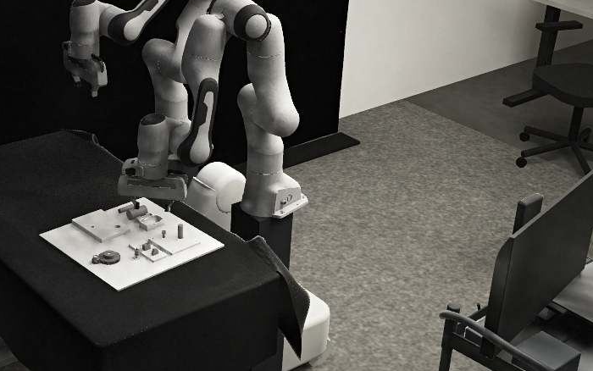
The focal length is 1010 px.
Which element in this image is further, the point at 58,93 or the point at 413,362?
the point at 58,93

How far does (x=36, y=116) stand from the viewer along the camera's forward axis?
431.9 cm

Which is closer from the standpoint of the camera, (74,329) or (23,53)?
(74,329)

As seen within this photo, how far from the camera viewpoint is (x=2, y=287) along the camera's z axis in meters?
2.879

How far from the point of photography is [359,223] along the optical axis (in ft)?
15.796

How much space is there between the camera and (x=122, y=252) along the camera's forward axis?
2.907 metres

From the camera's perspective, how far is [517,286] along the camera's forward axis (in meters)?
2.395

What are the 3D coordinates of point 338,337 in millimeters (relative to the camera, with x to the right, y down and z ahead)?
(164, 596, 3971)

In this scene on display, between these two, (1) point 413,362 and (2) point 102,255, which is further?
(1) point 413,362

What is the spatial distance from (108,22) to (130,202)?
1.842 ft

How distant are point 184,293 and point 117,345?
0.273m

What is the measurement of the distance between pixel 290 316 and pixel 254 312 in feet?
0.835

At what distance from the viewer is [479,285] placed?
4.387m

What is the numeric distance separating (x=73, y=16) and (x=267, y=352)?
1167mm

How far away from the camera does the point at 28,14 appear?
13.479ft

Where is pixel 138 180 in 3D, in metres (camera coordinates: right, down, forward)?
(-0.460, -0.014, 2.953)

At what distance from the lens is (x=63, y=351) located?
2665 mm

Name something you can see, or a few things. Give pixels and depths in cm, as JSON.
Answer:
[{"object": "white task board", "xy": [80, 247], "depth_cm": 291.8}, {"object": "monitor", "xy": [540, 264], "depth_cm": 249.3}]
